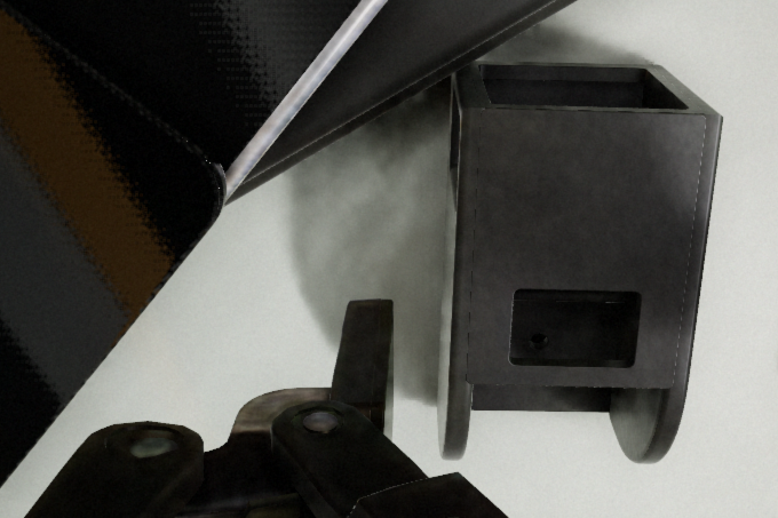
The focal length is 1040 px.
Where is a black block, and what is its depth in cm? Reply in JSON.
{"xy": [637, 149], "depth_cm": 17.6}
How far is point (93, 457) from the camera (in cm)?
10.9
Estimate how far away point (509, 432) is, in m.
0.246
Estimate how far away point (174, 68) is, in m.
0.178
